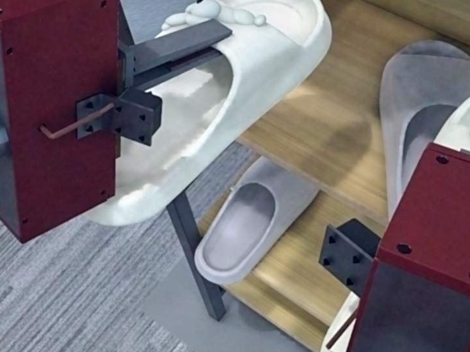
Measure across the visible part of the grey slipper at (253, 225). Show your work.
True span ≈ 9.5 cm
Edges: (225, 201), (273, 243)
Apparent span = √((273 − 225)² + (243 − 201)²) = 64 px
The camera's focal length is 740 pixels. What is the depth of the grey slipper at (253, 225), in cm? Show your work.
Depth = focal length × true span / apparent span = 740 × 9.5 / 64 = 109.8 cm
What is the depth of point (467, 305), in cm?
25.8
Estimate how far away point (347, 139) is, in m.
0.757
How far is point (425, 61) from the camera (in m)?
0.745
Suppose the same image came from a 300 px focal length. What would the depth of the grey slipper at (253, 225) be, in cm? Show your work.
Depth = focal length × true span / apparent span = 300 × 9.5 / 64 = 44.5 cm
